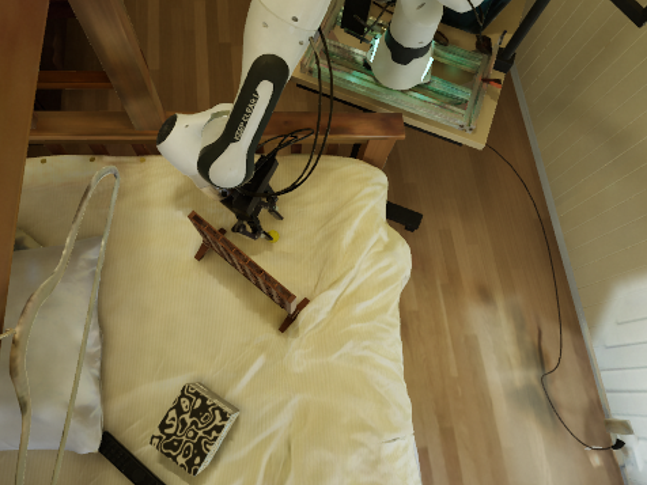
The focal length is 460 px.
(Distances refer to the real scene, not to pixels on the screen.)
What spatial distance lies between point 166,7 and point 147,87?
1.697 m

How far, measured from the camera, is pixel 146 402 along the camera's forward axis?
3.290 ft

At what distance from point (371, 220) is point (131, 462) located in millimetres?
746

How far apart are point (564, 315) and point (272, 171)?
161.2 cm

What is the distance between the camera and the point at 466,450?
178.1 centimetres

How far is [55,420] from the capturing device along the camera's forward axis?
85.4 centimetres

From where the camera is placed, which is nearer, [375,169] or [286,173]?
[286,173]

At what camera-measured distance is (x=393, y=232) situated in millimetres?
1224

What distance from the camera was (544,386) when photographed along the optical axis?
1.862m

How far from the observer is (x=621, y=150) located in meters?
1.709

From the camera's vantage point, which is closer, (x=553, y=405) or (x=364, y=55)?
(x=364, y=55)

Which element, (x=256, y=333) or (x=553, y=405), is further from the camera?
(x=553, y=405)

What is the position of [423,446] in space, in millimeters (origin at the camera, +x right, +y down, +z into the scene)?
(378, 772, 1769)

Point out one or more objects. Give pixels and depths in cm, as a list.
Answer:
- patterned box (190, 431): 89.1 cm
- black remote (127, 458): 94.0 cm

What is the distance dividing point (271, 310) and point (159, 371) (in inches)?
10.96

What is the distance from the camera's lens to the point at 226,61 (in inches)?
87.92

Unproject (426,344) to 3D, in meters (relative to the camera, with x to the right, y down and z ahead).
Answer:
(0.417, 0.415, 1.895)

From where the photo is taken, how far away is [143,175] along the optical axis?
1.130m
